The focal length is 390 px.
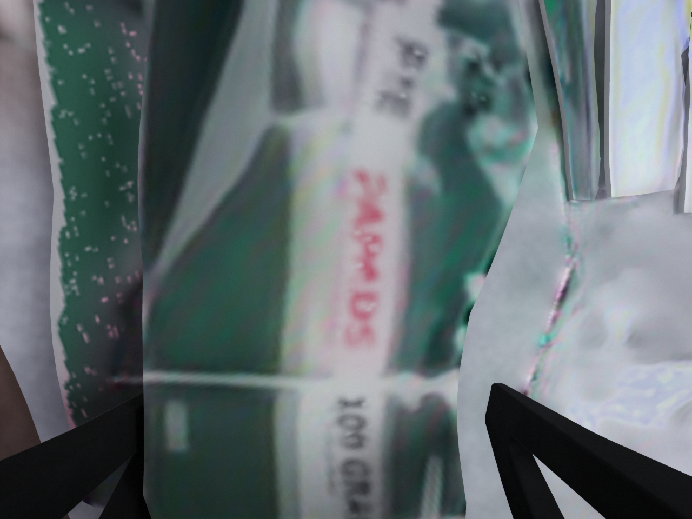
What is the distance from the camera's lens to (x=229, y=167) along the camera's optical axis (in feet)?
0.256

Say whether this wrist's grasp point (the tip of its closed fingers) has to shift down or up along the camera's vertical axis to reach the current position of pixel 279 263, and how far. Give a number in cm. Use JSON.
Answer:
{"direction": "up", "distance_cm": 3.9}

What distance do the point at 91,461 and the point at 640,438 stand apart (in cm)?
17.9

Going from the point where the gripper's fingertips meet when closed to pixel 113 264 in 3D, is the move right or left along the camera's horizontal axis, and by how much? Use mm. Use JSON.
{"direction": "left", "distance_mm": 60}

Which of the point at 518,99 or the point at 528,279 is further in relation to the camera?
the point at 528,279

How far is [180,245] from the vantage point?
3.09 inches

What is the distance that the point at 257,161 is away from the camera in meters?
0.079

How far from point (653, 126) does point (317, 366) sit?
14.8 centimetres

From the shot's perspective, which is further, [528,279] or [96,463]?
[528,279]

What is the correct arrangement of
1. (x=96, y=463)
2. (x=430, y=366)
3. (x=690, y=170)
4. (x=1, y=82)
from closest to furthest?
1. (x=96, y=463)
2. (x=430, y=366)
3. (x=1, y=82)
4. (x=690, y=170)

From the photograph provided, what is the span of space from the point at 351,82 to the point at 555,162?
0.100m

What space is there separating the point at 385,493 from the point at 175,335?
0.061m

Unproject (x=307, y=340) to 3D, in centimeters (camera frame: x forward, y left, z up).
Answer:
(8.5, 0.8, -1.8)

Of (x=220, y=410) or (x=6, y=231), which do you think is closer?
(x=220, y=410)

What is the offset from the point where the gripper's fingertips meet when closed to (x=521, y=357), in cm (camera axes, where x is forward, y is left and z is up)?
(3.3, -6.8, 0.4)

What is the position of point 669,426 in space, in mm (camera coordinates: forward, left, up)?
(146, -122, -63)

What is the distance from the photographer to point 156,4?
0.076 meters

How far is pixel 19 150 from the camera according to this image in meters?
0.120

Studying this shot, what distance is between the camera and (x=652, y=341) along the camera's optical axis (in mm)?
138

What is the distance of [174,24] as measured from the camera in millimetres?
75

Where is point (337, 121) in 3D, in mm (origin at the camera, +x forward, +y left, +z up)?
(81, 2, 29)

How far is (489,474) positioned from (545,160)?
0.395ft

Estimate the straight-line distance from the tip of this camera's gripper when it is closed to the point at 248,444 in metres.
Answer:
0.033

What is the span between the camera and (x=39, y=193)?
123mm

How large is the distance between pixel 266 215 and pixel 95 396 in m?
0.076

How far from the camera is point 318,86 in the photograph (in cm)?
7.8

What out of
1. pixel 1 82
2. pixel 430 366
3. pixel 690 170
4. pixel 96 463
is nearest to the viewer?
pixel 96 463
